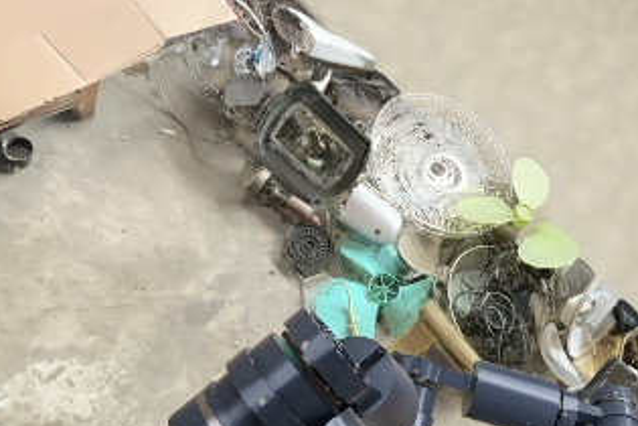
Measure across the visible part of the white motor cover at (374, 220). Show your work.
Actual size ~ 16.1 cm
Opposite edges: (346, 196), (396, 238)
Size in the image = sqrt((396 - 346)**2 + (238 - 196)**2) = 65 px
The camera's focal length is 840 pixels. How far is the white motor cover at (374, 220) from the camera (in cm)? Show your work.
Depth = focal length * actual size / size in the image = 840 * 16.1 / 65 = 208.1 cm
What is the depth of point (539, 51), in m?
2.790
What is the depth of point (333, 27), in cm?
246.9
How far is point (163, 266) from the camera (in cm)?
186.4
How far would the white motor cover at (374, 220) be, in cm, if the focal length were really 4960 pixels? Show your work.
Depth = focal length * actual size / size in the image = 4960 * 16.1 / 65 = 1228.6 cm
